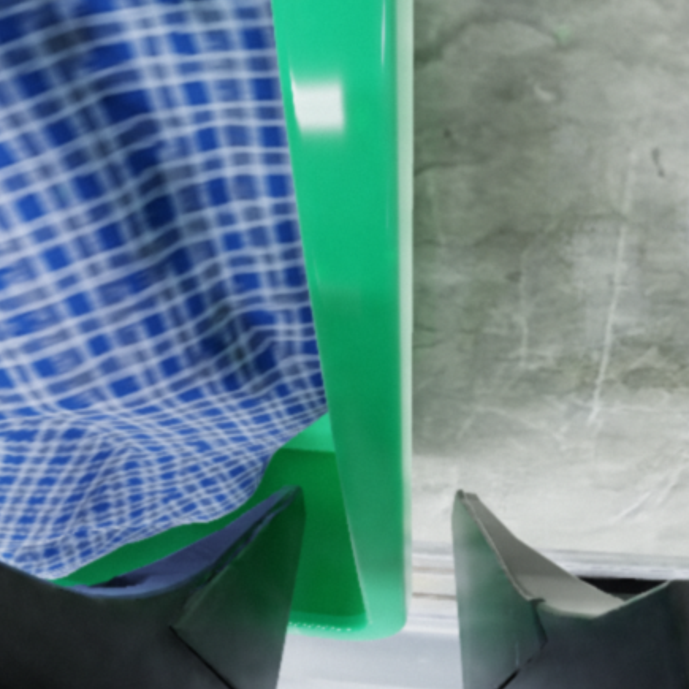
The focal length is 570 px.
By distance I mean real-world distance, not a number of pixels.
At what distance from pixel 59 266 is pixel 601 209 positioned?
10.7 centimetres

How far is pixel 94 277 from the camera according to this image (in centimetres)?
7.6

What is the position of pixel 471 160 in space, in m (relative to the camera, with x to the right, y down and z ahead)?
(0.026, -0.041, 0.118)

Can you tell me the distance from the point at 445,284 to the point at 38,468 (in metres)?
0.101

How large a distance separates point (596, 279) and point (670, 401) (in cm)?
5.1

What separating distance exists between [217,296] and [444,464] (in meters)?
0.119

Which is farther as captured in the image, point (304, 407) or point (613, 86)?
point (304, 407)

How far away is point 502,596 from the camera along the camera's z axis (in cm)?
8.2

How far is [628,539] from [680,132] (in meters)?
0.165

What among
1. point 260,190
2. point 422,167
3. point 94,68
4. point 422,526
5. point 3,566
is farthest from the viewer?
point 422,526

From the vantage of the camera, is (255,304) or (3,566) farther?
(255,304)

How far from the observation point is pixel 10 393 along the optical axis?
0.079 metres

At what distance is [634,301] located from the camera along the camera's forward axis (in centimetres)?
13.1

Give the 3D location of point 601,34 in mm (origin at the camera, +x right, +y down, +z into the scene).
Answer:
(46, -64, 93)

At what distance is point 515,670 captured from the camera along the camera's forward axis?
0.070 m

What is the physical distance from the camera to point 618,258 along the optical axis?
0.125 metres

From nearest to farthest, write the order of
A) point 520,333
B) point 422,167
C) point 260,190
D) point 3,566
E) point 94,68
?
point 3,566
point 94,68
point 260,190
point 422,167
point 520,333

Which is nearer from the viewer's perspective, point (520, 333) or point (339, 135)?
point (339, 135)

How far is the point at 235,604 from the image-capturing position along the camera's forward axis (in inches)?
3.65

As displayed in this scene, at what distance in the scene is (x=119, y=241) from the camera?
76 mm

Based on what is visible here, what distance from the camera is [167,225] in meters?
0.083

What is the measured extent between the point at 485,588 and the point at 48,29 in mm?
112

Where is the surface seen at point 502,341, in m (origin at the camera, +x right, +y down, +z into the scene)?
(0.042, -0.002, 0.149)
